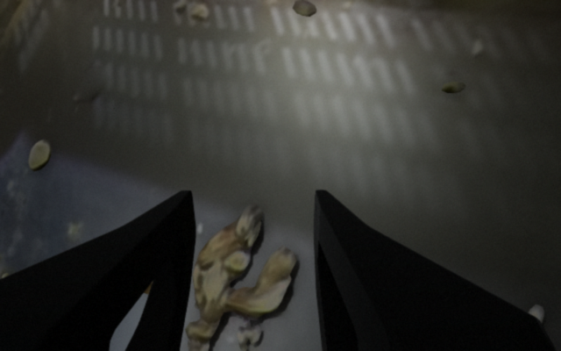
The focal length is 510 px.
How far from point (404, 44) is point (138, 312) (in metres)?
0.22

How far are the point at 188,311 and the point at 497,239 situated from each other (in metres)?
0.17

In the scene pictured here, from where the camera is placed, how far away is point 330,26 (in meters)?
0.31

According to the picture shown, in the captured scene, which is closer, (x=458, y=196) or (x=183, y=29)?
(x=458, y=196)

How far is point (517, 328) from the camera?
5.8 centimetres

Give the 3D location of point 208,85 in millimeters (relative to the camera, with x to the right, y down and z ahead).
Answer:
(-47, -58, 328)

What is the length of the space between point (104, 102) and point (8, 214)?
0.10 meters

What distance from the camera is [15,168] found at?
368mm

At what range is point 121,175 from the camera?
330mm

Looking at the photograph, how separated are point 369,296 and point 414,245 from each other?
7.53 inches

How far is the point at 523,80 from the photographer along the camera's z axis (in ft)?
0.84

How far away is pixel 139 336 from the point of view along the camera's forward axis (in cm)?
11.1

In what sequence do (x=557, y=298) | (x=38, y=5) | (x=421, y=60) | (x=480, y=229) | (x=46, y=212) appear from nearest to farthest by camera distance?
(x=557, y=298)
(x=480, y=229)
(x=421, y=60)
(x=46, y=212)
(x=38, y=5)

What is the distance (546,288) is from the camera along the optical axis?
22.3 centimetres

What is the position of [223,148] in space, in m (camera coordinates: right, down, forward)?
(-0.035, -0.016, 0.308)

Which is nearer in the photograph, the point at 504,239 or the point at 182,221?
the point at 182,221

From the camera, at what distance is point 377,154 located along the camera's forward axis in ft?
0.89
